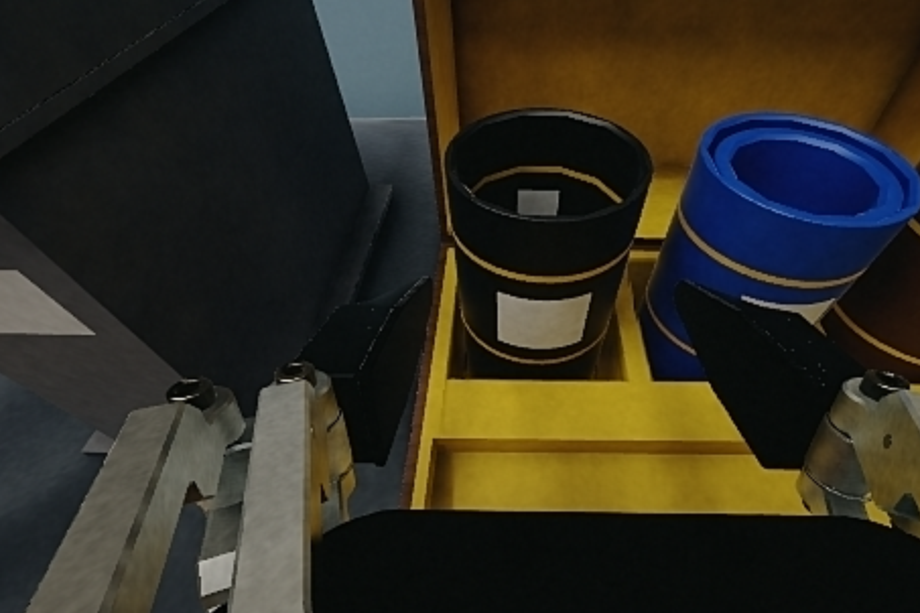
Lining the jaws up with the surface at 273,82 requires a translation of 12.0 cm left and 5.2 cm up.
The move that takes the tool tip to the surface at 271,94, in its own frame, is 12.0 cm left, 4.7 cm up and 9.8 cm forward.
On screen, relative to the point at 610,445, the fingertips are higher.
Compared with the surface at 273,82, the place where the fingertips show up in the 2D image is lower.
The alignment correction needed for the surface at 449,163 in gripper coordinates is 3.1 cm left and 3.0 cm up.
